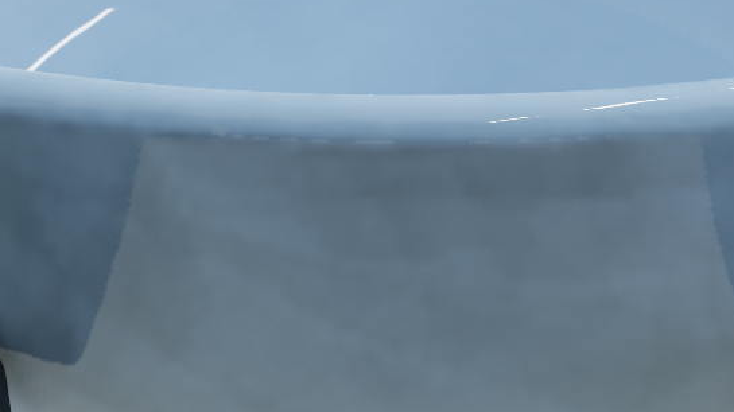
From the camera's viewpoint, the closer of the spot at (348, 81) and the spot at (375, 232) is the spot at (375, 232).
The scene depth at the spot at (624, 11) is 24 cm.
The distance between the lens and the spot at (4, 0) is 23 cm.
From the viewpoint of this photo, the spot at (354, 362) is 10 cm away.
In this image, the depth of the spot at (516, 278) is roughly 9 cm.
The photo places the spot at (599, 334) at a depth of 10 cm.
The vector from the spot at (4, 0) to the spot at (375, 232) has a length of 15 cm.
